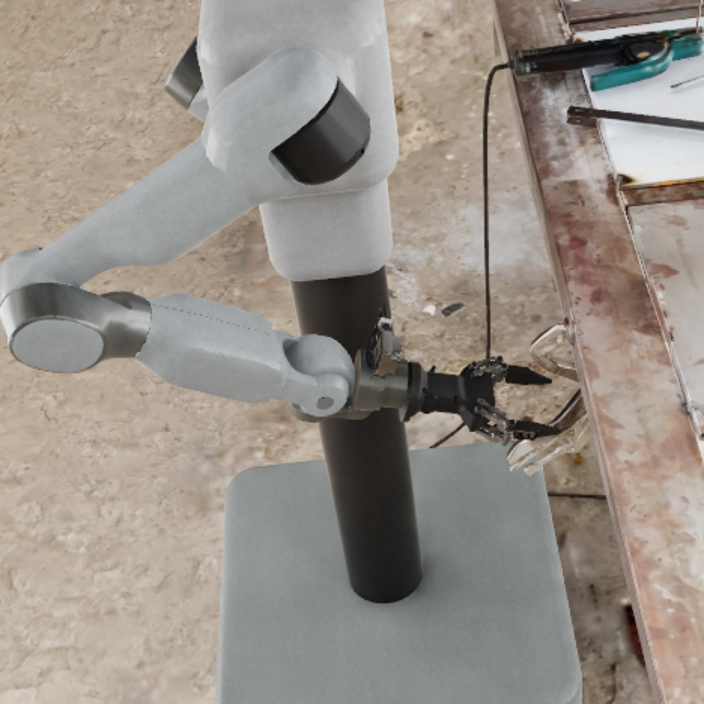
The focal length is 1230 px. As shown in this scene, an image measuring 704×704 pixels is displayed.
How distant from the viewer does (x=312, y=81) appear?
46.26 inches

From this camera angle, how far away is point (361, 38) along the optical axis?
125.3 cm

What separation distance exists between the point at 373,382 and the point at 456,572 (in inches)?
27.49

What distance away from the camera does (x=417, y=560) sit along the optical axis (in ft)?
6.694

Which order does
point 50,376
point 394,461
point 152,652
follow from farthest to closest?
point 50,376 → point 152,652 → point 394,461

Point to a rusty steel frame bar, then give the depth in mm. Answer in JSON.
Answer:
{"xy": [683, 622], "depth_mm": 1144}

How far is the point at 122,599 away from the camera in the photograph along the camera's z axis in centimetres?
245.1

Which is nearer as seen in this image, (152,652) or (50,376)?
(152,652)

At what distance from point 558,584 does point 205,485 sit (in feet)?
2.946

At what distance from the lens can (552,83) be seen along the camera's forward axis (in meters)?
1.840

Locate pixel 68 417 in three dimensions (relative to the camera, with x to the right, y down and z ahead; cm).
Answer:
(-65.2, 15.1, 284.7)

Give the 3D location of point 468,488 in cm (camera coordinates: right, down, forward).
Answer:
(21.1, 24.6, 222.0)

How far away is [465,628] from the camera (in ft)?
6.584

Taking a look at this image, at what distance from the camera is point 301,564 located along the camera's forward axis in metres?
2.139

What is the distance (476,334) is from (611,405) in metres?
1.541

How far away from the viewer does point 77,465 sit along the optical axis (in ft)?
8.965

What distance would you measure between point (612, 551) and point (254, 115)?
1.491 meters

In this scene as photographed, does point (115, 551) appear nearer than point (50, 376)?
Yes

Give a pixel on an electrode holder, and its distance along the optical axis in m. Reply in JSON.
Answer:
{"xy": [622, 48], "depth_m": 1.820}
